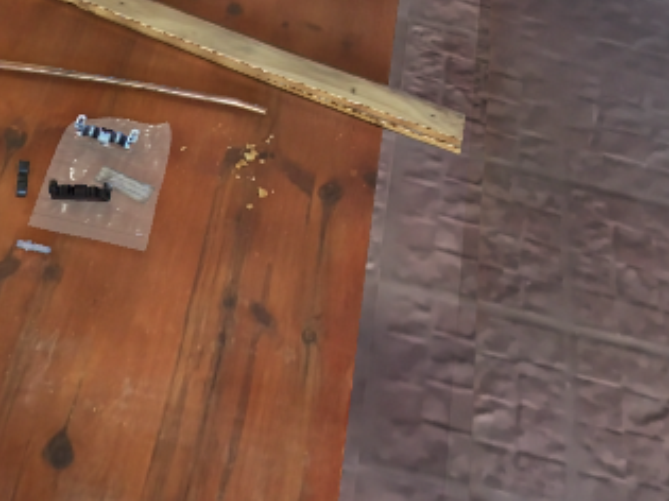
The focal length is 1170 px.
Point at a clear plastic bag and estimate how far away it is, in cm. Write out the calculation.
Position in the image: (103, 162)
Endpoints: (51, 164), (161, 188)
Size in pixels = sqrt((161 - 51)**2 + (188 - 164)**2) = 113 px
Real size ~ 12.9 cm
Depth = focal length * real size / size in pixels = 1170 * 12.9 / 113 = 133.6 cm
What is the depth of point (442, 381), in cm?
214.7
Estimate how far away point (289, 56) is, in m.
1.493
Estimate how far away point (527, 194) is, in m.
2.494
